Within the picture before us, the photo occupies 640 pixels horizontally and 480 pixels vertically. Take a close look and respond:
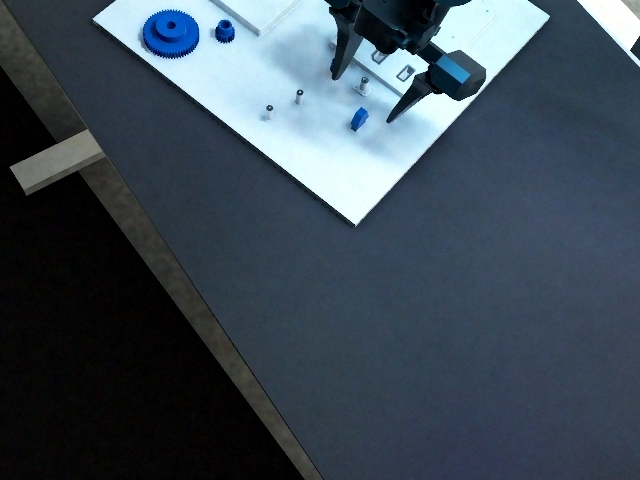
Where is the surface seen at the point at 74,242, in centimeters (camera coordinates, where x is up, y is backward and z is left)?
(-0.5, -184.0, 49.5)

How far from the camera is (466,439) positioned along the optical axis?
0.872 metres

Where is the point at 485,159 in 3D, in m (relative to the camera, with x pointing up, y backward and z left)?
(0.090, -1.010, -0.185)

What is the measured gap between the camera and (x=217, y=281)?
3.003 ft

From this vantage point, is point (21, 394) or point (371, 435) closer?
point (371, 435)

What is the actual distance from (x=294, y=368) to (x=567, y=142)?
415mm

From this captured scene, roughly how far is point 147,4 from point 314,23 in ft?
0.632

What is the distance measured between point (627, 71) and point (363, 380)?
0.512 m

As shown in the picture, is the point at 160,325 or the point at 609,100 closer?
the point at 609,100

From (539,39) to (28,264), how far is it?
45.12 inches

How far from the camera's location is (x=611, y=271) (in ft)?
3.168

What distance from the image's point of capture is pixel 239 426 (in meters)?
1.715

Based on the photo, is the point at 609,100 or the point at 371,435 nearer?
the point at 371,435

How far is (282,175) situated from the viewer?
0.975 metres

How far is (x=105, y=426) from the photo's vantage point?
169.0cm

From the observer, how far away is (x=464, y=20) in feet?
3.513

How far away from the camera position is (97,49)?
40.14 inches
